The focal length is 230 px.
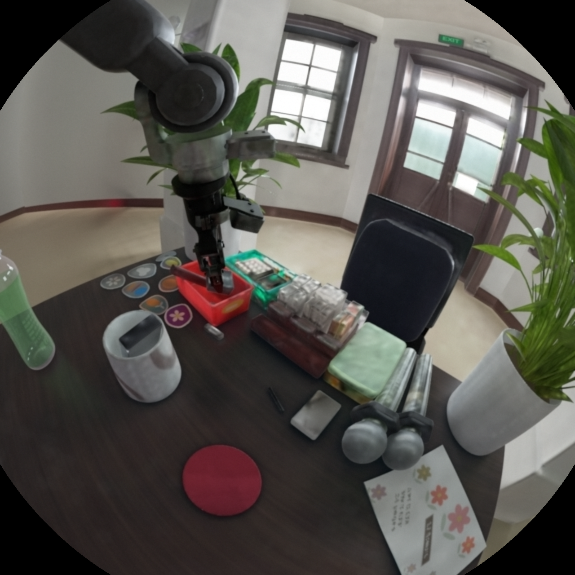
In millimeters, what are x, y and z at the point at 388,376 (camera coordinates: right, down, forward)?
(149, 131, 304)

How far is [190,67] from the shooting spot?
0.392ft

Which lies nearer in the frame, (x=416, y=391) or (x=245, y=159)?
(x=245, y=159)

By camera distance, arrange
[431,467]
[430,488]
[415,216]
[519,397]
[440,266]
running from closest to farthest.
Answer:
1. [519,397]
2. [430,488]
3. [431,467]
4. [440,266]
5. [415,216]

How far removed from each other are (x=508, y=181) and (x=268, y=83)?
1.869 feet

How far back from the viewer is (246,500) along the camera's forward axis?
0.173 m

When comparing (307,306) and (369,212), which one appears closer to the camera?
(307,306)

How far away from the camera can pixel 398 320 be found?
723mm

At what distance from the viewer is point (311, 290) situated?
1.320 feet

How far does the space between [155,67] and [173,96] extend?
0.114ft

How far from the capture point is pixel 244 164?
0.479 m

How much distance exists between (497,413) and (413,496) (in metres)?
0.155

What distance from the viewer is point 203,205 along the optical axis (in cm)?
25.0

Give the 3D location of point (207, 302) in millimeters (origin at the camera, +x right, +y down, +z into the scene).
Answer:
(-129, 23, 358)

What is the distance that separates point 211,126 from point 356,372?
0.351 metres

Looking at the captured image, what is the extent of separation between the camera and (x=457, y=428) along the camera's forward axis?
0.245 metres

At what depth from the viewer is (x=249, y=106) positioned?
357 mm
